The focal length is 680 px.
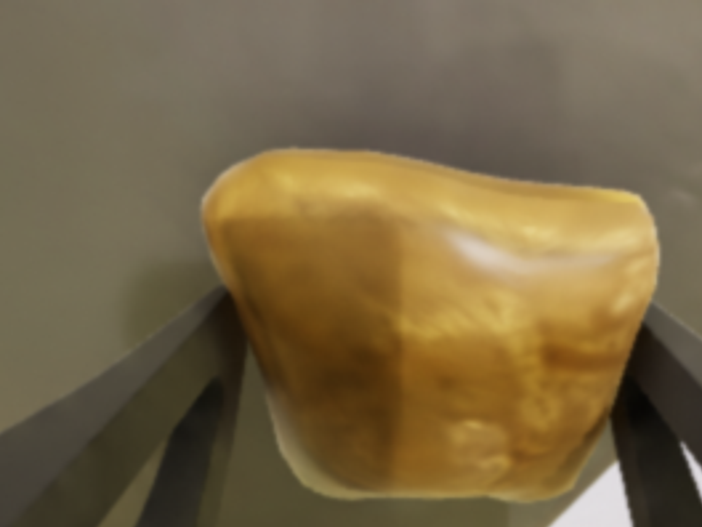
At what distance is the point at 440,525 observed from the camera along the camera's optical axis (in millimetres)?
214

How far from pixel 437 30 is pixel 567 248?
0.165 feet

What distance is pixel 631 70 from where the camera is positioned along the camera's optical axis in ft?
0.376

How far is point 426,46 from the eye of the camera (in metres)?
0.116

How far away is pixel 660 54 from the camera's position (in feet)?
0.368

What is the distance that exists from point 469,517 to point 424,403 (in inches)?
5.30

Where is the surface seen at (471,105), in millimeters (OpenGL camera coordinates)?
(23, 29, -122)

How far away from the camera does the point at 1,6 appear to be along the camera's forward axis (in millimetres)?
119

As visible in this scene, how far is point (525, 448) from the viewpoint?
0.097m

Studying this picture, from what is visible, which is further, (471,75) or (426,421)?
(471,75)

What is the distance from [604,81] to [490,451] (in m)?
0.067

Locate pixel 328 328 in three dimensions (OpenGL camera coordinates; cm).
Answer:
(-0.3, -0.8, -9.1)

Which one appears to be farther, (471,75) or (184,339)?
(471,75)

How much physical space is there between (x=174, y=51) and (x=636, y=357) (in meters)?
0.092

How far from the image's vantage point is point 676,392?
81 millimetres

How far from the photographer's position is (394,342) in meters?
0.088

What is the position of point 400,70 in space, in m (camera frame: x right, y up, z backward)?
(0.009, 0.035, -0.119)

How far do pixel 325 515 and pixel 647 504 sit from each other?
0.446 ft

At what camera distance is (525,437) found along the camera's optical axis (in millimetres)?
96
